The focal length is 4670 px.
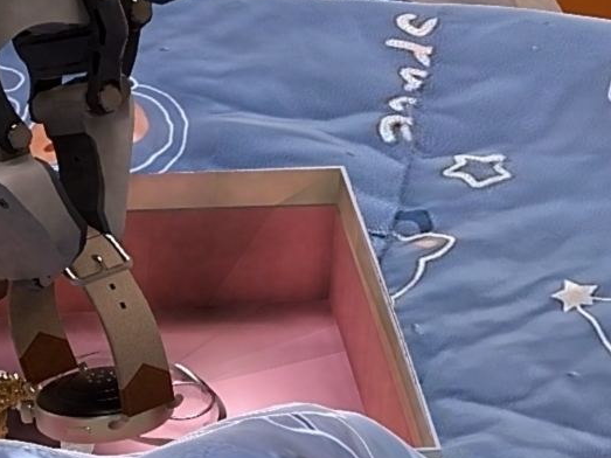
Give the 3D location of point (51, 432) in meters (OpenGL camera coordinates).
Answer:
(-0.073, -0.059, -1.343)

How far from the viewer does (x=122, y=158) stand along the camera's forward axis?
1.350 metres

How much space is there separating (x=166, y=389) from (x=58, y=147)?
79mm

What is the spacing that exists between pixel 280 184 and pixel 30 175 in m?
0.157

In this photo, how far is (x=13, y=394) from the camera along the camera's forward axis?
4.575 ft

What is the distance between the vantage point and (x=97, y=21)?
1.332 meters

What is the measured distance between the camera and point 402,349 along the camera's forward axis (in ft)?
4.499

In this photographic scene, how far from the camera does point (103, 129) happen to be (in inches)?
53.01

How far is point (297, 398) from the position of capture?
1.431 metres

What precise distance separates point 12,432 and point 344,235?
0.124 metres

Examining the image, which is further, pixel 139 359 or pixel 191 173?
pixel 191 173

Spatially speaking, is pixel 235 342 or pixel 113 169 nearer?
pixel 113 169

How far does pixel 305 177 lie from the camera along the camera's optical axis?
1.450 metres

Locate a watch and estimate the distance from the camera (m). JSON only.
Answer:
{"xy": [37, 330], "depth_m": 1.370}

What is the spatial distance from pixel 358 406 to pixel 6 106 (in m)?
0.180

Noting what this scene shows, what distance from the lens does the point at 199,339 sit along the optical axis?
1454 mm

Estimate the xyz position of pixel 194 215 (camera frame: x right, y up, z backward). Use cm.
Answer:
(-3.4, 0.4, -145.1)
